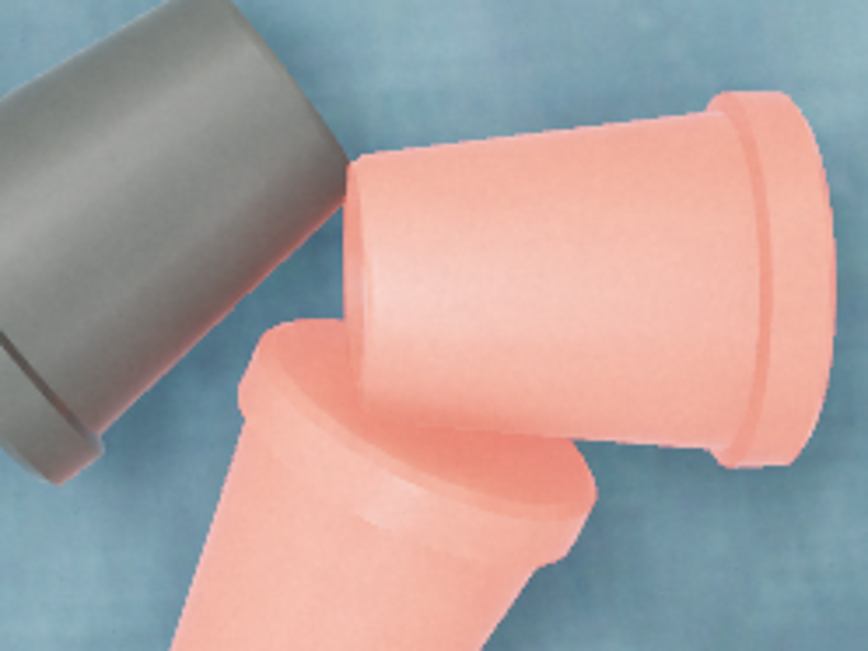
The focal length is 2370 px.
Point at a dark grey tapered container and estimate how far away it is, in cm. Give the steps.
Location: (166, 148)
Opposite edges: (12, 91), (199, 340)
Size in the image = √((199 - 12)² + (340 - 91)²) = 311 px
Real size ≈ 2.3 cm
Distance = focal length · real size / size in the image = 2370 · 2.3 / 311 = 17.5 cm
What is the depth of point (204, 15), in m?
0.18
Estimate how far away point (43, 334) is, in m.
0.17
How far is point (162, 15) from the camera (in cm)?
18.0
